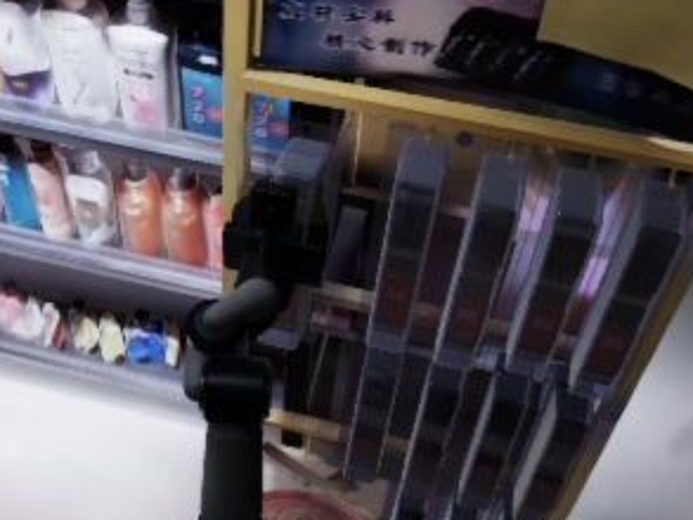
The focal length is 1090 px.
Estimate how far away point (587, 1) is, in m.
1.00
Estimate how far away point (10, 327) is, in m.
2.06
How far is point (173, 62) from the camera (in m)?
1.37
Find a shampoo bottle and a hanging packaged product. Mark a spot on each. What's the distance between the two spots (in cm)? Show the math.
Shampoo bottle: at (190, 237), depth ≈ 163.7 cm
Hanging packaged product: at (481, 216), depth ≈ 109.2 cm
Difference in the image plane ≈ 31.0 cm
Depth difference = 163.7 - 109.2 = 54.5 cm
Total distance = sqrt(difference in the image plane^2 + depth difference^2) = sqrt(31.0^2 + 54.5^2) = 62.7 cm
